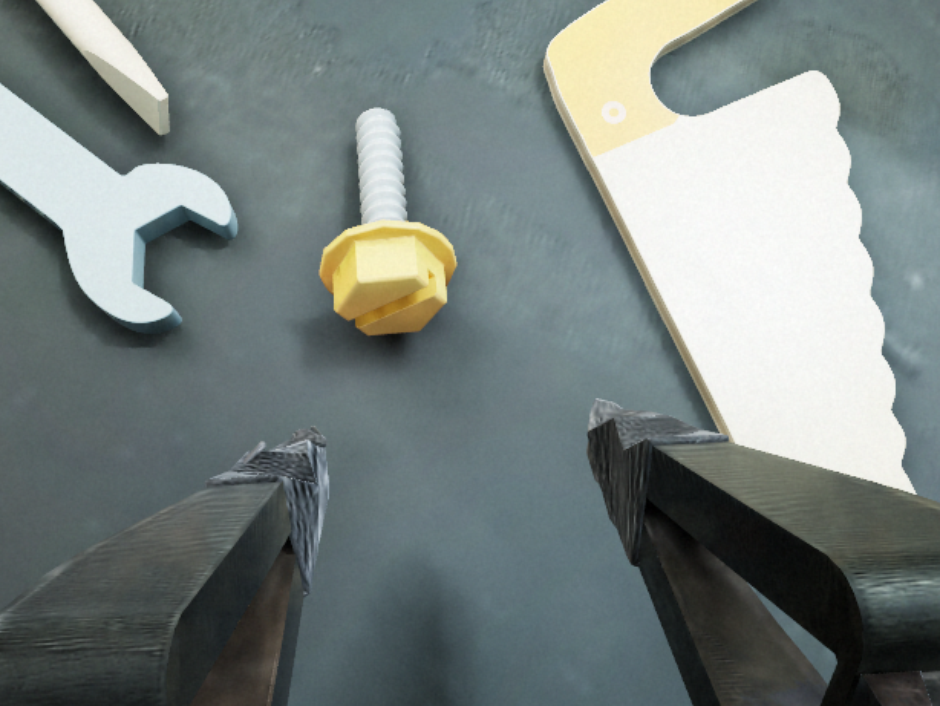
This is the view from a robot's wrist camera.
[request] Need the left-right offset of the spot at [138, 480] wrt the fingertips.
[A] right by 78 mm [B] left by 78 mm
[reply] B
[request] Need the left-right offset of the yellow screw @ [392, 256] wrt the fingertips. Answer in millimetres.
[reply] Left by 11 mm
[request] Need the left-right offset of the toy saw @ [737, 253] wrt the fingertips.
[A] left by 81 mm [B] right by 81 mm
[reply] B
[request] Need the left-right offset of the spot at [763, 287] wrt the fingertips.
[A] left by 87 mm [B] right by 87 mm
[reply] B
